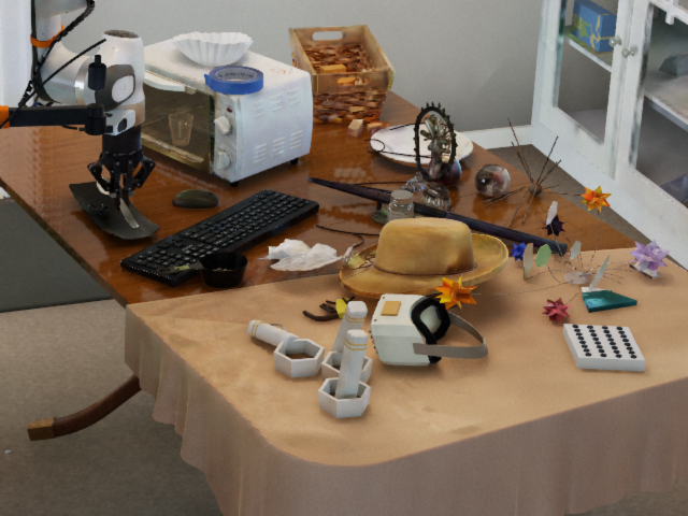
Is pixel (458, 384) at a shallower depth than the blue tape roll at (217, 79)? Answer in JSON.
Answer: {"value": true}
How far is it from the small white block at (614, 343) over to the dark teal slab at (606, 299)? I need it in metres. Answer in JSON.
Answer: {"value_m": 0.20}
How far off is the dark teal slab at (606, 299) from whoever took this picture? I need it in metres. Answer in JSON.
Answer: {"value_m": 3.50}
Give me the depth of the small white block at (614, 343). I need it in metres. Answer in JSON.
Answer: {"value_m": 3.31}
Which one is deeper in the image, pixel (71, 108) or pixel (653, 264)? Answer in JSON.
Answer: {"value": "pixel (653, 264)"}
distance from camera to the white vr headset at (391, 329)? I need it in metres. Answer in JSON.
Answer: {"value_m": 3.21}
